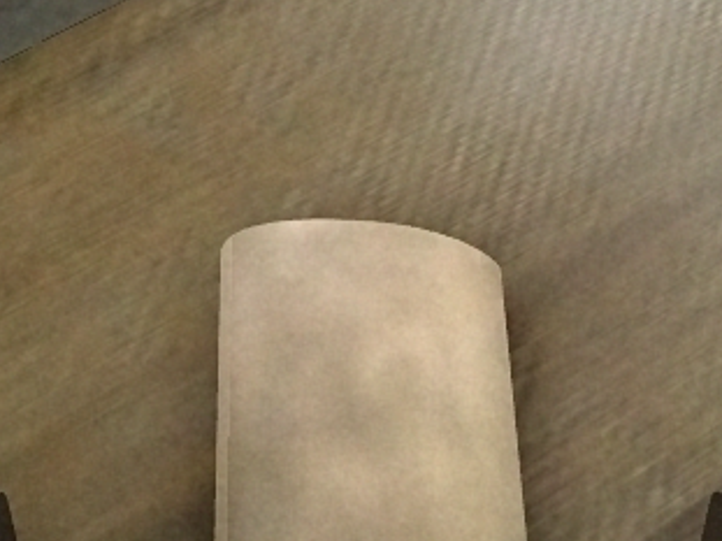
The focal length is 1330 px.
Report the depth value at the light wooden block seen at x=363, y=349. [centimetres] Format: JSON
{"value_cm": 13.3}

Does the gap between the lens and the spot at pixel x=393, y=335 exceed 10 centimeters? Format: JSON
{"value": true}

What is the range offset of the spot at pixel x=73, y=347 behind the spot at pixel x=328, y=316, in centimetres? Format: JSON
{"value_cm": 3.3}

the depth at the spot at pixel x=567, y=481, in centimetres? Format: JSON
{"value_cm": 15.9}

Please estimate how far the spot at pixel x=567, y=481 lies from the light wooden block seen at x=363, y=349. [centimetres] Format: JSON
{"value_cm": 3.9}

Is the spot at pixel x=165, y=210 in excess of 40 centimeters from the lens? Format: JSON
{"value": false}

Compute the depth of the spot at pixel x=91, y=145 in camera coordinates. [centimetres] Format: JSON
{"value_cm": 18.3}

